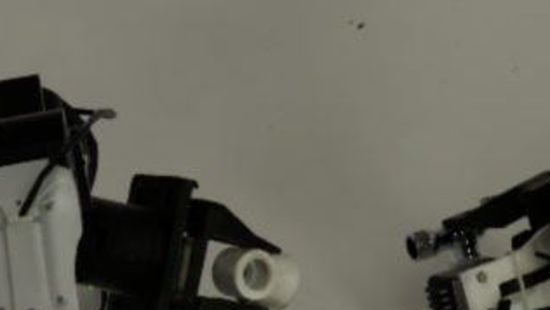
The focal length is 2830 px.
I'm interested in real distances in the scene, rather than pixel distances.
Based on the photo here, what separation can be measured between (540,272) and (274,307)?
18.3 cm

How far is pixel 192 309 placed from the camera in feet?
5.926

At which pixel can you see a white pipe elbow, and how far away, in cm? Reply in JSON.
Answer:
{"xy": [272, 274], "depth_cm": 184.4}

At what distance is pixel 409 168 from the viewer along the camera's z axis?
209.6 centimetres

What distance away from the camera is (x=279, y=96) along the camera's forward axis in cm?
213.9

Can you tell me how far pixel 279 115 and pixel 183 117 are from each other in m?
0.072

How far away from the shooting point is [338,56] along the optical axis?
2154 millimetres

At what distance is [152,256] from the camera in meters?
1.792

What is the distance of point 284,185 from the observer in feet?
6.878

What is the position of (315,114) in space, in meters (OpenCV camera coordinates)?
(0.031, -0.031, 2.128)

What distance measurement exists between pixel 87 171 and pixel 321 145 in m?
0.350

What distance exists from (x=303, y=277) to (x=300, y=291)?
0.012 metres

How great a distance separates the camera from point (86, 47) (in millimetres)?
2176

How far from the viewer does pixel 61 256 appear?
160.1 centimetres

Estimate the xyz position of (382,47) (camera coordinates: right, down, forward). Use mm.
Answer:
(82, -82, 2156)
